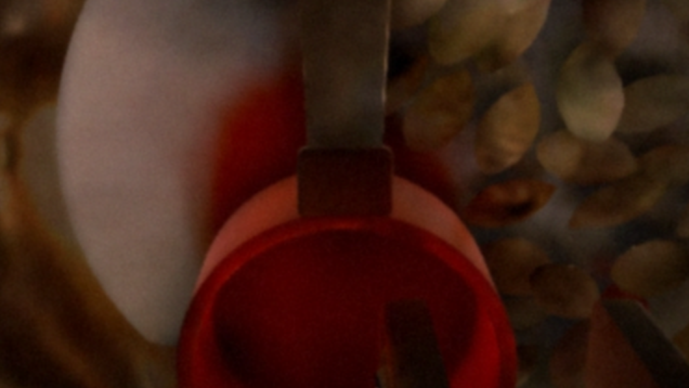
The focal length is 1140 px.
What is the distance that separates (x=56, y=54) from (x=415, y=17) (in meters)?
0.057

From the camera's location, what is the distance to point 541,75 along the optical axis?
0.189 meters

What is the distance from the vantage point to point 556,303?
20.6 cm

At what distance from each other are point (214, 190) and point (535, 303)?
0.201 ft

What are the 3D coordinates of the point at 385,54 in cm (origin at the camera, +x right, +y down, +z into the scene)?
(0.6, -2.0, 16.5)

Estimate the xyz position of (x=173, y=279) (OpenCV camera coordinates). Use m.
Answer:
(-0.031, 0.016, 0.206)

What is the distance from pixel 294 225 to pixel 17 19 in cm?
5.3

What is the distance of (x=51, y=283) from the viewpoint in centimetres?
19.9

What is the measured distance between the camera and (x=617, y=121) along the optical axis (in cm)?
18.8

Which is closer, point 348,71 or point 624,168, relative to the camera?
point 348,71

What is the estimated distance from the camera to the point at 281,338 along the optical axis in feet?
0.666

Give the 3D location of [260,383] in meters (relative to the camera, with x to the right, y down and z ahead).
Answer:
(-0.015, 0.034, 0.205)

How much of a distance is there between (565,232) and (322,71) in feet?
0.209

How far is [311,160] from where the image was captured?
16.6 centimetres

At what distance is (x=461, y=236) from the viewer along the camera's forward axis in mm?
181

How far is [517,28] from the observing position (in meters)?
0.181

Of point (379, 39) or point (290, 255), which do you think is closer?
point (379, 39)

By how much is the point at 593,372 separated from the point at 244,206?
0.206 ft

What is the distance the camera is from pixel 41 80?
181mm

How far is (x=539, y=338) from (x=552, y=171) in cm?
4.0
